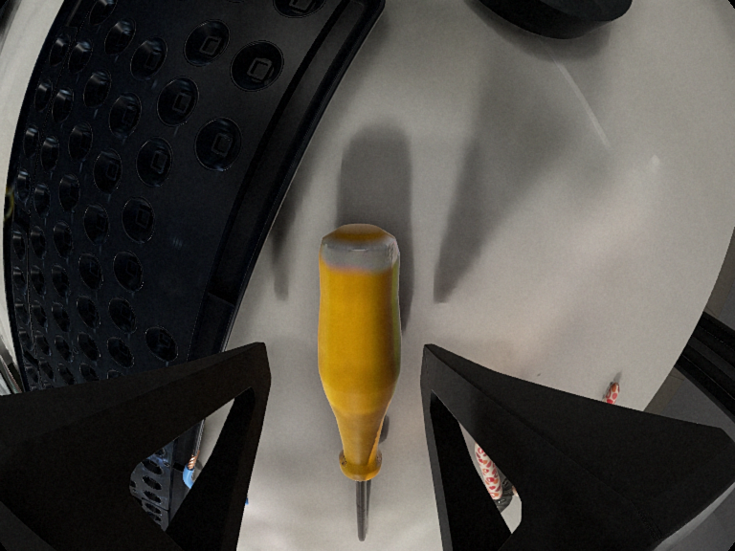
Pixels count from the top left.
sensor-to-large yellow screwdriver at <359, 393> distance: 8.0 centimetres
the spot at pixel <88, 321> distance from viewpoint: 9.1 centimetres
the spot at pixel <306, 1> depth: 6.4 centimetres
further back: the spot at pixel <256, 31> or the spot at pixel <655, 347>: the spot at pixel <655, 347>
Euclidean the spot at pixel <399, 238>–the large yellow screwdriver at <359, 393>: 4.6 centimetres
